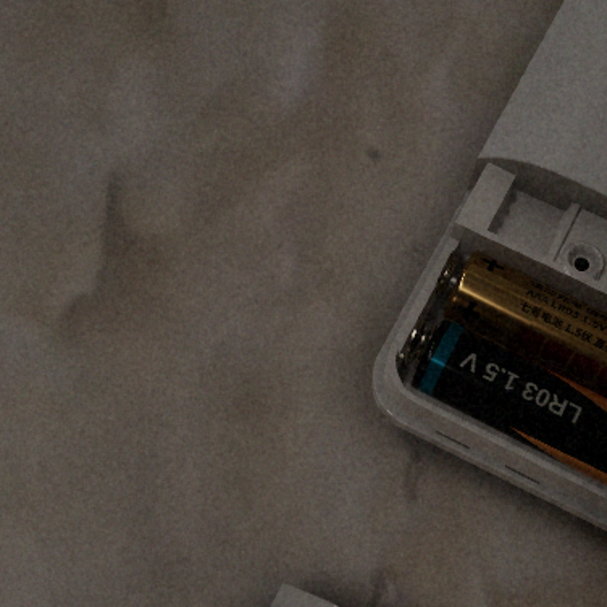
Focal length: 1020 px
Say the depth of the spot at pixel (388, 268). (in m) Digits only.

0.149

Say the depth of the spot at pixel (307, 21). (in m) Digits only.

0.166

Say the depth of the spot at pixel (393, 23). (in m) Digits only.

0.166

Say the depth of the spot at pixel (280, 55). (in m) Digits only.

0.163

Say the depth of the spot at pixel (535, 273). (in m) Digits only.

0.134

